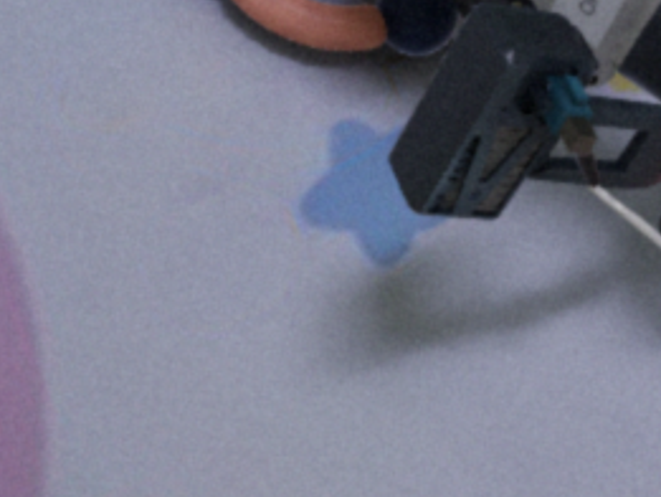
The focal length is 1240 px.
- Measured from the camera, is the spot at pixel <631, 51> farther than the pink curved stick at <325, 26>?
- no
- Depth estimate for the spot at pixel <510, 176>, please. Reply in plain English.
- The spot at pixel <510, 176> is at a depth of 37.0 centimetres.
- need distance the spot at pixel <558, 31> to the pink curved stick at <325, 26>
Reply in plain English.
- As the crow flies, the spot at pixel <558, 31> to the pink curved stick at <325, 26> is 17.2 centimetres.
- From the camera, how far is the spot at pixel <598, 39>? Reply in plain English.
- From the look of it, the spot at pixel <598, 39> is 42.3 centimetres from the camera.
- How far apart are the spot at pixel <631, 51> and the spot at pixel <598, 39> in real space, point to point? Reply in plain English.
- Measured point to point, the spot at pixel <631, 51> and the spot at pixel <598, 39> are 1.6 centimetres apart.
